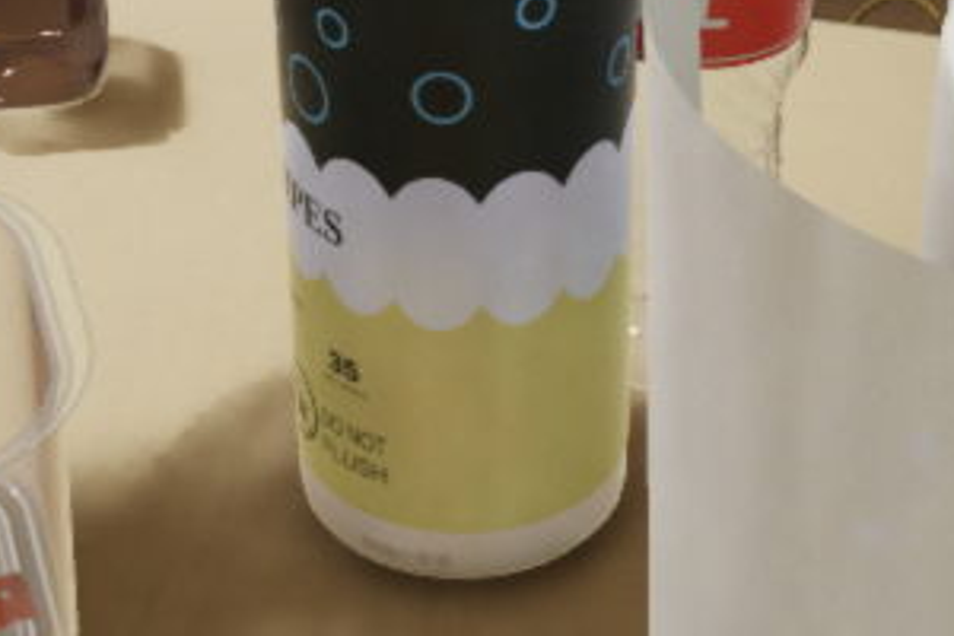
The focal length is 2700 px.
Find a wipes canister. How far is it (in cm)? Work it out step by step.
Position in the image: (395, 173)
Opposite edges: (279, 112), (635, 112)
Size in pixels = 635 - 279 = 356 px
True size ≈ 8.2 cm
Distance from the camera = focal length × true size / size in pixels = 2700 × 8.2 / 356 = 62.2 cm
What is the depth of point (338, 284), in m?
0.63
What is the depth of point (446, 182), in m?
0.61
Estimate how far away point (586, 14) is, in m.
0.60
